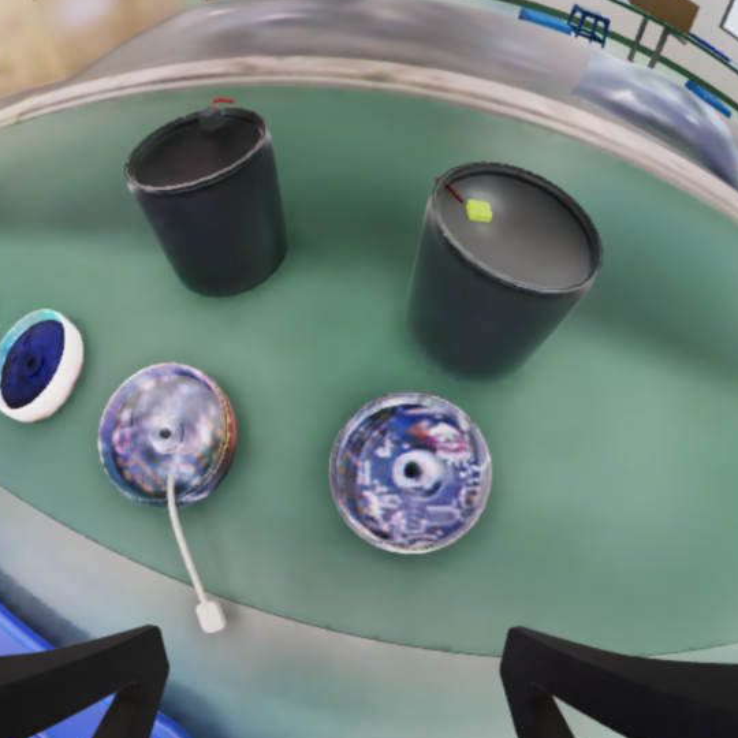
Q: how far away is the black cylindrical container at 530,276 from the camera in this shot
[centimeters] Digits only.
A: 11.9
Q: Distance between point 470,454 and the long pale side rail at 588,127 please
[centimeters] Digits only.
A: 35.0
Q: What distance is the long pale side rail at 588,127 from the camera at? [centimeters] Digits only.
A: 29.5
Q: How much distance separates the camera from point 119,431? [centimeters] Digits only.
A: 15.1
Q: What's the distance to point 507,708 from the camera position? [centimeters] Digits only.
A: 11.7
